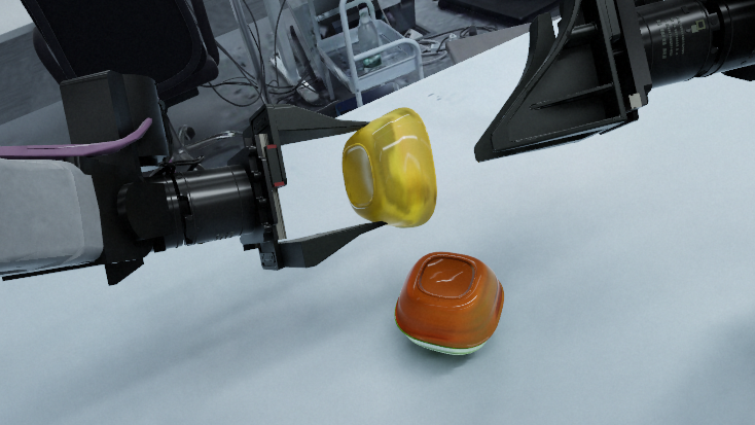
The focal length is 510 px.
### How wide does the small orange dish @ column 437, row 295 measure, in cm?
approximately 9.2cm

